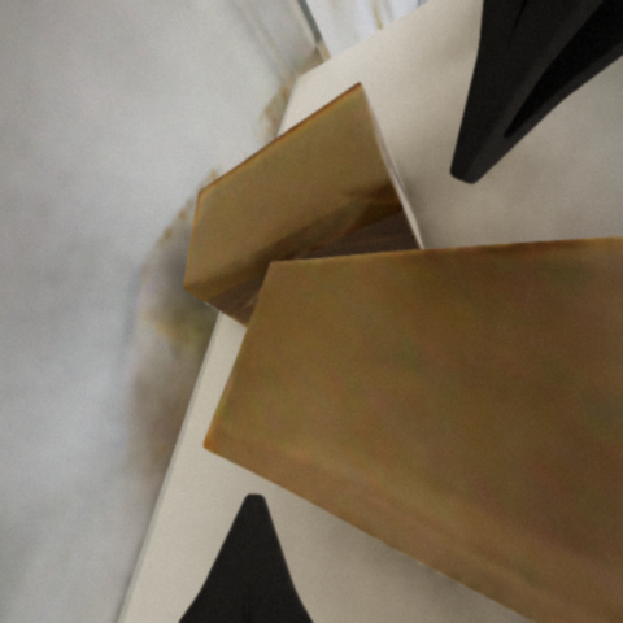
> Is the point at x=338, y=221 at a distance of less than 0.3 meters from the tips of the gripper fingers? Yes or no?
yes
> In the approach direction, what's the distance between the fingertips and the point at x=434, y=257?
about 5.5 centimeters
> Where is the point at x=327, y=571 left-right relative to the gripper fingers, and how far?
3.6 centimeters to the right
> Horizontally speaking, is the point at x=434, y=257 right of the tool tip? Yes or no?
yes
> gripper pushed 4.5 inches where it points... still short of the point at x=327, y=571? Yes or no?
no
